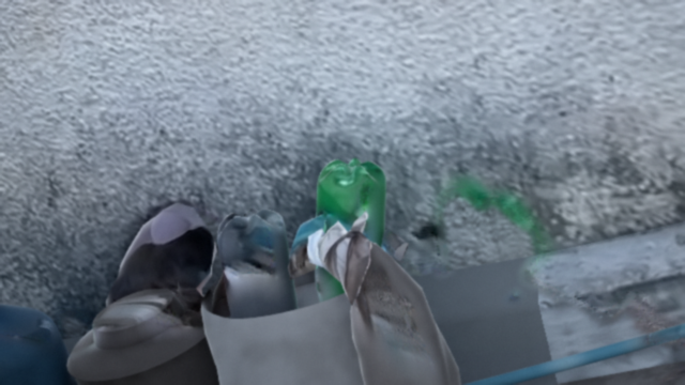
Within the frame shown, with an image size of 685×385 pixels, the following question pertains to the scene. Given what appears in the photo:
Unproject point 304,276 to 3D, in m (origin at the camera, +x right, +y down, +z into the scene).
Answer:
(-0.054, 0.120, 2.284)

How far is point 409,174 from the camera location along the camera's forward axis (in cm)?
228.7

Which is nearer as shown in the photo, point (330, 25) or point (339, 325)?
point (339, 325)

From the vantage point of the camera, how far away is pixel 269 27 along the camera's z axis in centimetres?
225.9

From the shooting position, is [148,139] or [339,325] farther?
[148,139]

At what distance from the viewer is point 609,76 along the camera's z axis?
7.070 feet

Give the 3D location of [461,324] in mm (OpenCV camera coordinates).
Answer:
(170, 188, 2285)

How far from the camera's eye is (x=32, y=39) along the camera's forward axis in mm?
2366

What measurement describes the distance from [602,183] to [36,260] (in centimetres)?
89.5

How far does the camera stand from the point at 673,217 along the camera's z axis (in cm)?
220.6

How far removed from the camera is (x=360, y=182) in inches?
82.96

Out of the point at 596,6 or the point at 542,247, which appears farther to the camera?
the point at 542,247

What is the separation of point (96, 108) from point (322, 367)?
0.571m

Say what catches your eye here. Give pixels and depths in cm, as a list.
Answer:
- grey-brown bag [400,356]: 197.4 cm

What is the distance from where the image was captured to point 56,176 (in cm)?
244.4

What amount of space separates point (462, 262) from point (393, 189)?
0.146m

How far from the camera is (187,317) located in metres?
2.284

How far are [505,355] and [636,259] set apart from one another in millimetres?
231
